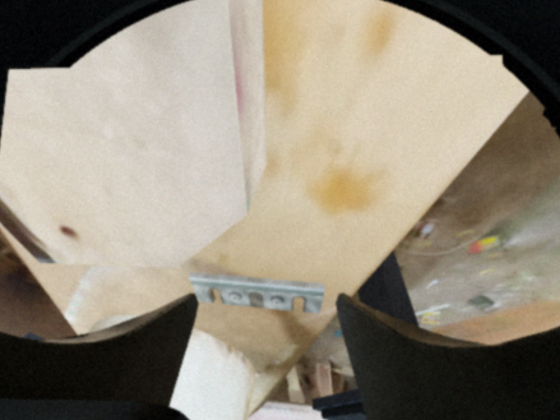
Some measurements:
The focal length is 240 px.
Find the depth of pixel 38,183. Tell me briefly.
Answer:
About 7.3 centimetres from the camera.
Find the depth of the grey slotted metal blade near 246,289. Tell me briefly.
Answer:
About 14.6 centimetres from the camera.
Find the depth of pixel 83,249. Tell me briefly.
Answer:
About 8.9 centimetres from the camera.
